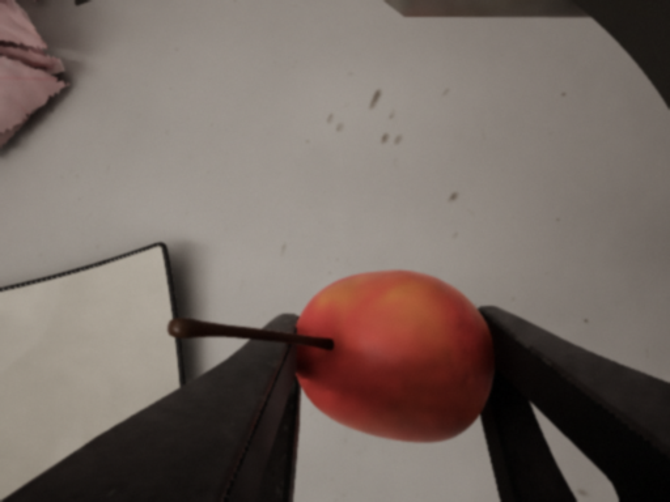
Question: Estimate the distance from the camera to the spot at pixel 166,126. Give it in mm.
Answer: 449 millimetres.

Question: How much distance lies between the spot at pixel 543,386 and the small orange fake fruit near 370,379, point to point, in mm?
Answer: 27 millimetres.

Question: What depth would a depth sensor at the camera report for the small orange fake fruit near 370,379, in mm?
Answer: 85 millimetres.

